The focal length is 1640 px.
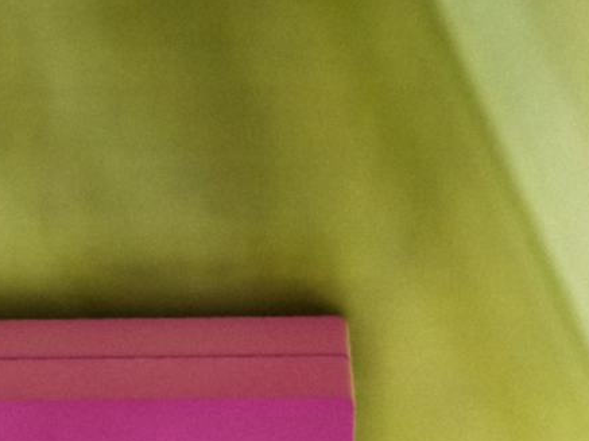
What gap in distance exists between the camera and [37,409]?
19.7 centimetres

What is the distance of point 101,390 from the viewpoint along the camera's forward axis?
198 mm

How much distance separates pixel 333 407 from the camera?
0.198 m

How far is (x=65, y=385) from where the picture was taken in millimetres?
199

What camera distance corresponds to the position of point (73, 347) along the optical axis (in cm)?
20.7

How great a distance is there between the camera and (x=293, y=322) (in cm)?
21.2

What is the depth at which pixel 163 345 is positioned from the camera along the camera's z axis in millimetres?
207

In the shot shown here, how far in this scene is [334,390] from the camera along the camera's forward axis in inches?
7.80

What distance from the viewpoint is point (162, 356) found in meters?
0.205
